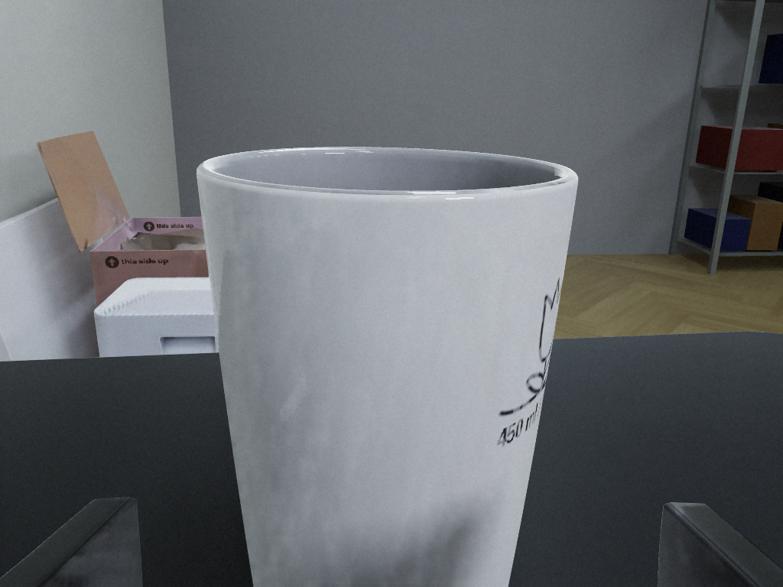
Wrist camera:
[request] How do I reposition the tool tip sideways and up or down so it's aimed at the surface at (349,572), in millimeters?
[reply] 9 millimetres left and 18 millimetres down
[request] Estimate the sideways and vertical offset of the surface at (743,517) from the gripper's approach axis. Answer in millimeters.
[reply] 126 millimetres right and 46 millimetres down
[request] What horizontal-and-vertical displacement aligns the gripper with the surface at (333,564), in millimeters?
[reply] 13 millimetres left and 16 millimetres down
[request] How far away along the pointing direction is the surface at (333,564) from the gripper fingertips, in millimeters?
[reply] around 18 millimetres
